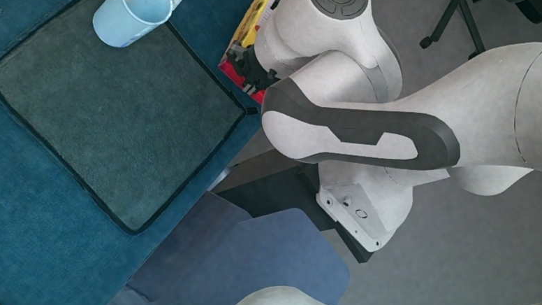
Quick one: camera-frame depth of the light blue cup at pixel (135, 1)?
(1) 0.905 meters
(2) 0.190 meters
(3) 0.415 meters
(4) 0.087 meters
(1) 0.905 meters
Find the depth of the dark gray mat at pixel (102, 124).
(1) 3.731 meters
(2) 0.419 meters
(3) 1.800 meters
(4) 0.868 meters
(4) 0.868 meters
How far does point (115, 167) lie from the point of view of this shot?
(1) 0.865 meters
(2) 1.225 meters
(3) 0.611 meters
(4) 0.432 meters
(1) 0.865 meters
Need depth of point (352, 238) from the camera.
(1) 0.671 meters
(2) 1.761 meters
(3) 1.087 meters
(3) 1.087 meters
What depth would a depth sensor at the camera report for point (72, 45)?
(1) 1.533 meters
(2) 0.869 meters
(2) 0.869 meters
